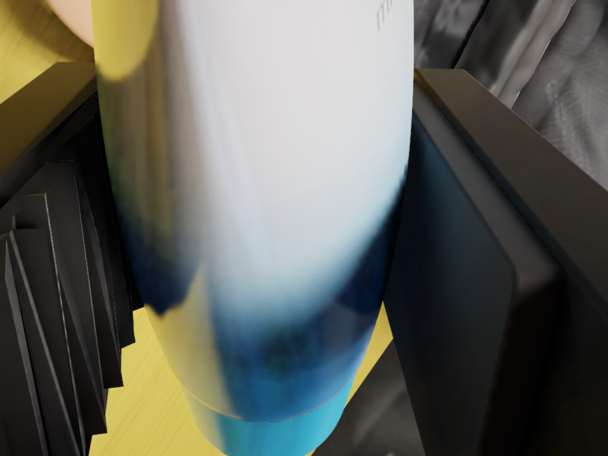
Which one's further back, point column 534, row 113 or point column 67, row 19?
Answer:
point column 534, row 113
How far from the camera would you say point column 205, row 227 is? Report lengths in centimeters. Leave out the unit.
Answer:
3.7
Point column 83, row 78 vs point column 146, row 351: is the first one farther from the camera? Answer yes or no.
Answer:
No
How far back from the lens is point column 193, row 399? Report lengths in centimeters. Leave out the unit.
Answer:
9.2
